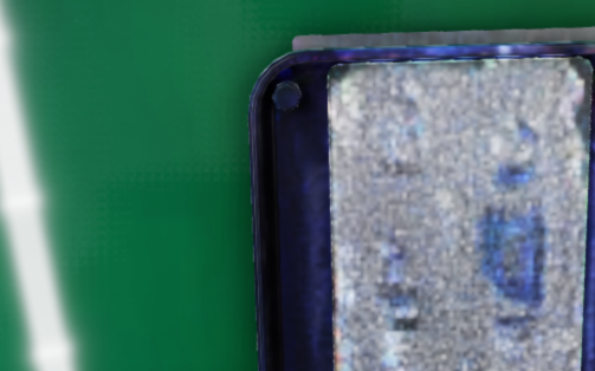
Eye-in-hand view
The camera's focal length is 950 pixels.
At what distance from the camera does the opened phone housing at 435,272 appear?
The camera is 130 millimetres from the opened phone housing at 435,272.
Tell me if the point at 388,320 is nearer to the camera than 70 millimetres. (Y/N)
N.
Is the point at 90,188 out past 300 millimetres from the camera? (Y/N)
N.
please estimate depth for the point at 458,232
129 millimetres.
What depth would a depth sensor at the camera report for the point at 20,271?
141 millimetres from the camera.
What is the depth value of the point at 246,233?
Roughly 139 millimetres from the viewpoint.
Tell me the distance from the viewpoint to the point at 221,227.
The camera is 139 millimetres from the point at 221,227.
Find the distance between the point at 198,58 and the camera.
It's roughly 134 millimetres from the lens.
